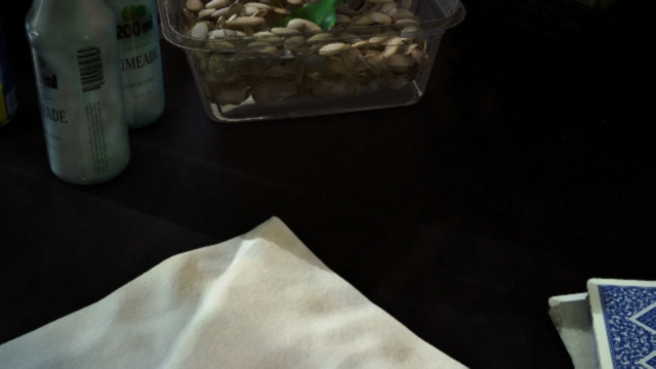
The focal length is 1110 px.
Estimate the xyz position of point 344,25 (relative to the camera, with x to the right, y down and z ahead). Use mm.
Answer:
(11, -108, 754)

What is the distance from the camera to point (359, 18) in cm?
74.2

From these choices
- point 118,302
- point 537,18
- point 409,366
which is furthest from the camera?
point 537,18

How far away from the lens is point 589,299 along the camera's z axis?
1.719 feet

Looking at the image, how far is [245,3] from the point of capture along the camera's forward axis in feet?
2.467

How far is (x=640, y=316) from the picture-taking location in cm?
51.0

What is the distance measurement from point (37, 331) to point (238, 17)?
0.263 meters

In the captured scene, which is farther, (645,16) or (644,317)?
(645,16)

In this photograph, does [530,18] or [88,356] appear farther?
[530,18]

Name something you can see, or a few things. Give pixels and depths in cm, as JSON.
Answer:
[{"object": "bottle", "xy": [89, 144], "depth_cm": 62.4}, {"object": "seed", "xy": [247, 22], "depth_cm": 70.0}]

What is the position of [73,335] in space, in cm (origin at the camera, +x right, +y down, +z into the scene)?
(-12.0, 7.1, 52.2)

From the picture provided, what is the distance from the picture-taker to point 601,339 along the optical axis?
496 millimetres

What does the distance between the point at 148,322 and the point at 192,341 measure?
3.1 cm

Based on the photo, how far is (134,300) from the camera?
54.0 cm

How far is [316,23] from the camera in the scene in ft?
2.389

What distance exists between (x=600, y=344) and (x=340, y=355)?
0.116 metres

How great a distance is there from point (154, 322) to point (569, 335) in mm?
195

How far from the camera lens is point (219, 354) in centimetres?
50.5
